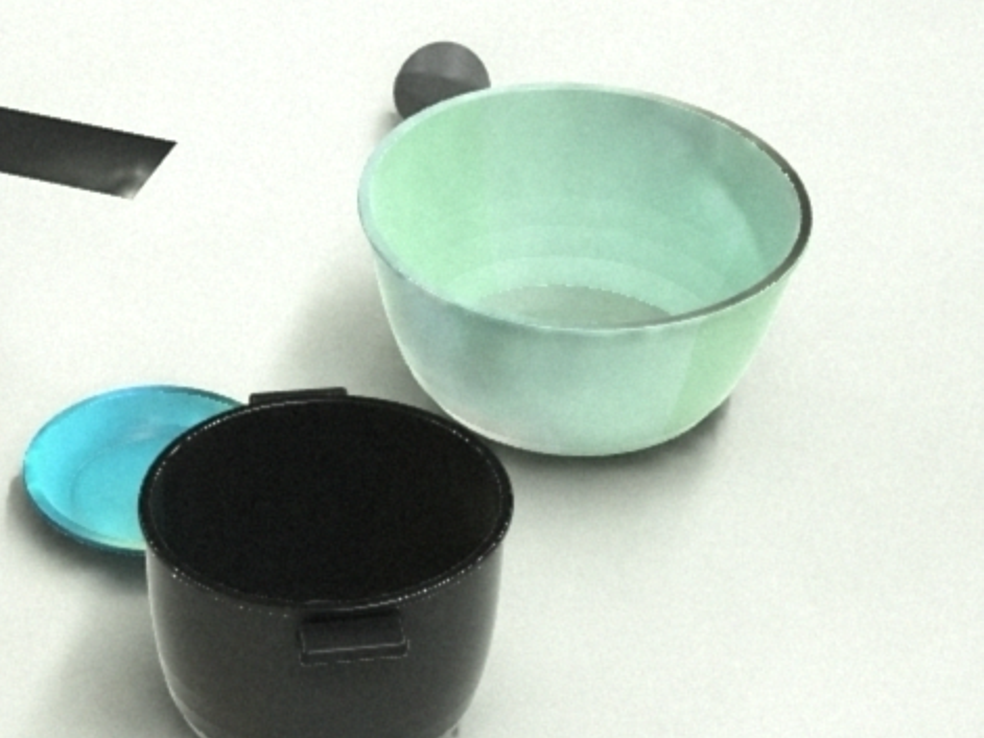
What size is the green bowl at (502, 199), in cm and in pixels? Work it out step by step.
True size ≈ 14.6 cm
Edge pixels: (376, 268), (795, 268)
Size in the image = 795 - 376 = 419 px
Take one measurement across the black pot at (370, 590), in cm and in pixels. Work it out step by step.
True size ≈ 11.4 cm
Edge pixels: (146, 556), (497, 611)
Size in the image = √((497 - 146)² + (611 - 556)²) = 355 px
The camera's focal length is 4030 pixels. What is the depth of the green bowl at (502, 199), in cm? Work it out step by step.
Distance = focal length × true size / size in the image = 4030 × 14.6 / 419 = 140.4 cm
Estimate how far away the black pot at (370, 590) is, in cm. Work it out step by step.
Distance = focal length × true size / size in the image = 4030 × 11.4 / 355 = 129.4 cm
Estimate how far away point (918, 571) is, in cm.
139.4
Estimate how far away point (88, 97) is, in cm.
164.3
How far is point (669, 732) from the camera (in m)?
1.32
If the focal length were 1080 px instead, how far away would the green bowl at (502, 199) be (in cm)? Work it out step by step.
Distance = focal length × true size / size in the image = 1080 × 14.6 / 419 = 37.6 cm
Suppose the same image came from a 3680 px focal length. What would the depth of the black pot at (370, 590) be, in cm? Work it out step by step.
Distance = focal length × true size / size in the image = 3680 × 11.4 / 355 = 118.2 cm
